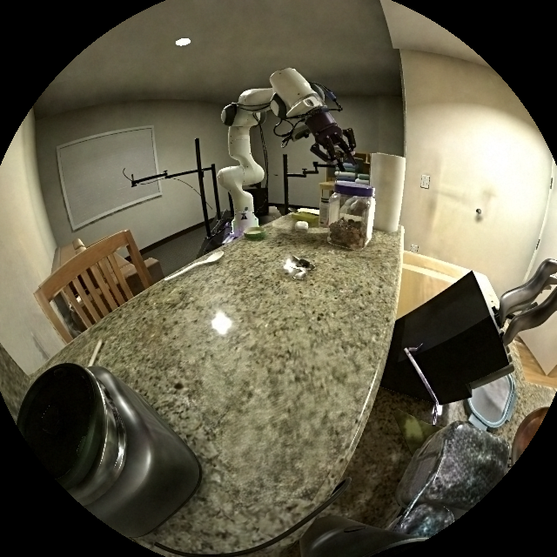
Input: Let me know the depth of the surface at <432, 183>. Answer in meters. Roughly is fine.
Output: 1.34
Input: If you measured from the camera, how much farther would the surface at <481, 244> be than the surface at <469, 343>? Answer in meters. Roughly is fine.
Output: 1.08
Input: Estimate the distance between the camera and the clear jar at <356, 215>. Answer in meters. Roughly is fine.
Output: 0.49
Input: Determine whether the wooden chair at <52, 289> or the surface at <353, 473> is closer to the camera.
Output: surface at <353, 473>
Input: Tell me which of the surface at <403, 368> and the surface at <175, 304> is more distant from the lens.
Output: surface at <175, 304>
